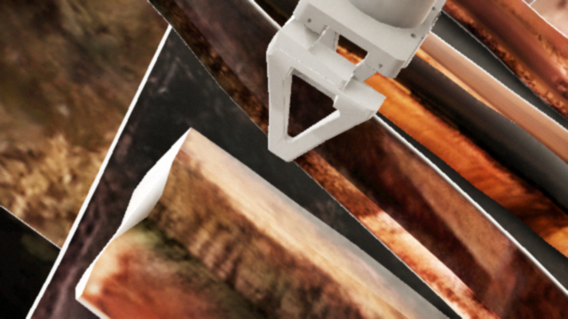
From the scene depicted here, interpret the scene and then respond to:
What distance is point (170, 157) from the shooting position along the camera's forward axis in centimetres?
81.3

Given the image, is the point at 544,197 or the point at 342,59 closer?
the point at 342,59

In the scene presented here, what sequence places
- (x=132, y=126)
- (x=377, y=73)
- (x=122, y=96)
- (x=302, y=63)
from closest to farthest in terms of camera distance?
(x=302, y=63)
(x=132, y=126)
(x=377, y=73)
(x=122, y=96)

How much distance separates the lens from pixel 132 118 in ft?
3.12

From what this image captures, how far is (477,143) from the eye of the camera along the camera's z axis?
110.7cm

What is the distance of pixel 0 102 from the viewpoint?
212.1 cm

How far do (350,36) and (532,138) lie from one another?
1.379 ft

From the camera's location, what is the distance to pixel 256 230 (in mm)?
798

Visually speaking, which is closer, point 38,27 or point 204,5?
point 204,5

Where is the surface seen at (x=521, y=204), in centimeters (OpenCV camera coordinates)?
(18.6, 3.5, 113.3)

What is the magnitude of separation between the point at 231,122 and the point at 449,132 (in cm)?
19.4

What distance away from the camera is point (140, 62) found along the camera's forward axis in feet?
7.57

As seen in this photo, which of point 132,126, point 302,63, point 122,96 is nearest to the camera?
point 302,63

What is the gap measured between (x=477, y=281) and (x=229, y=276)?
6.11 inches

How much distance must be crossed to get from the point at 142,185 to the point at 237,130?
0.17 meters

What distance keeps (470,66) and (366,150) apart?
39.6 cm

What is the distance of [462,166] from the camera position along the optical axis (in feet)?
3.69

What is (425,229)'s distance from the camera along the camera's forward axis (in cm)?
83.4

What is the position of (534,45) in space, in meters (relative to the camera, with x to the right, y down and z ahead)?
(0.223, -0.101, 1.283)

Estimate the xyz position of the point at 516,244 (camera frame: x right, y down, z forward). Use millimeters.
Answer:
(139, 51, 863)

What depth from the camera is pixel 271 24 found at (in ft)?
2.77

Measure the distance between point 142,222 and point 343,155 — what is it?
13.1 cm

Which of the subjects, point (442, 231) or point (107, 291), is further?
point (442, 231)
